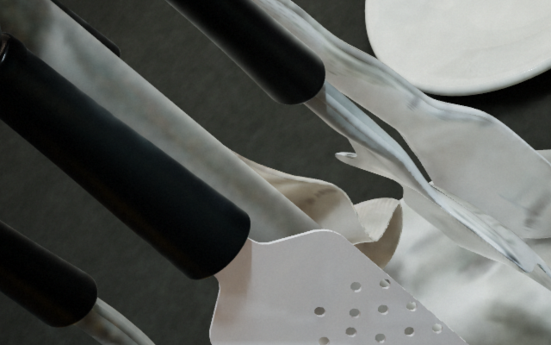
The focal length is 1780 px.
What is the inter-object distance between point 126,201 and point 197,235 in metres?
0.015

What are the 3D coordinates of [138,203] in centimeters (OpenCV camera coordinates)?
(-2.3, 0.5, 29.8)

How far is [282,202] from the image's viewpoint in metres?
0.358

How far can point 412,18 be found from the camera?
50.4cm

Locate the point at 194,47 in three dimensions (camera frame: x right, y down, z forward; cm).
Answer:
(-2.6, -4.1, 57.8)

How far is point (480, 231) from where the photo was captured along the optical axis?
337 mm

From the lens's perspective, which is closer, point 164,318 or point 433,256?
point 433,256

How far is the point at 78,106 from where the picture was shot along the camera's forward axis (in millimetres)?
286

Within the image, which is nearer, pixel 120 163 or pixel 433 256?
pixel 120 163

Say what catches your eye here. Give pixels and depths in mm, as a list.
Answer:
- toy ladle (75, 305): 325 mm
- kitchen utensil (245, 334): 328 mm

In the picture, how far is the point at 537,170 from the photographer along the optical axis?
1.306 ft

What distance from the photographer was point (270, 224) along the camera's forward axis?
0.353 m

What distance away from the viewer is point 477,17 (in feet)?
1.620

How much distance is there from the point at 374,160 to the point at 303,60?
0.126 feet

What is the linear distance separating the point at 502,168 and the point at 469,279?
0.039 metres

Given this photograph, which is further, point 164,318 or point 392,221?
point 164,318

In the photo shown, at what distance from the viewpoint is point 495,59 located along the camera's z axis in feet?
1.556
